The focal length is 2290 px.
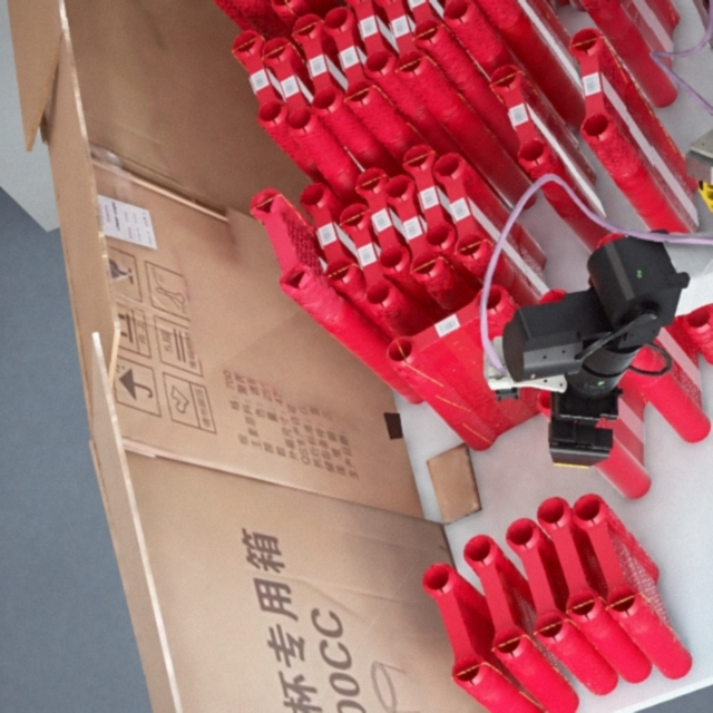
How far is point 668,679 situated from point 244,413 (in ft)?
1.783

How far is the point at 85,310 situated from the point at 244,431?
0.262 meters

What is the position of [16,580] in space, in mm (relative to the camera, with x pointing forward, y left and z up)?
(3788, 563, -371)

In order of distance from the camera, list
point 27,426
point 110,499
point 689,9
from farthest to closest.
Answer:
point 27,426
point 689,9
point 110,499

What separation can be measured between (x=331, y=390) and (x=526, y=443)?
235 mm

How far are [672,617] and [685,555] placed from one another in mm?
73

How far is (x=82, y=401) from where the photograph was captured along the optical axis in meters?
3.903

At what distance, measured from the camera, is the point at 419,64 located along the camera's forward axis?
2.575 meters

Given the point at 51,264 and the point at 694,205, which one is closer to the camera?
the point at 694,205

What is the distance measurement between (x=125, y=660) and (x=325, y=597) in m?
1.272

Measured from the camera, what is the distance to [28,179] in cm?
397.7

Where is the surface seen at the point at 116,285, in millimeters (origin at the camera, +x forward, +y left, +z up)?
(2474, 259, 76)

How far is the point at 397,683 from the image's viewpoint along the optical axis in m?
2.424

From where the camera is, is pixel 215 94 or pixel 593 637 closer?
pixel 593 637

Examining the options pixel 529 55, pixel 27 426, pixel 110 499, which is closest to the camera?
pixel 110 499

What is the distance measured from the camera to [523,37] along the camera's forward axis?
264.8 centimetres

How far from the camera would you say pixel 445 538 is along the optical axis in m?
2.640

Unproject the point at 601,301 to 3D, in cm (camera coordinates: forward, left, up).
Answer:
(208.9, -22.3, 5.0)

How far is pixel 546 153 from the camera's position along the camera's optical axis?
8.277ft

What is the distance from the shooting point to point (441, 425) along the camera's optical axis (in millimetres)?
2719

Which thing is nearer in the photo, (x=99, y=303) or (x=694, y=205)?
(x=99, y=303)

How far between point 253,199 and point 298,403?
0.792 feet

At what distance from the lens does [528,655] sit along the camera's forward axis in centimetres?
236.7
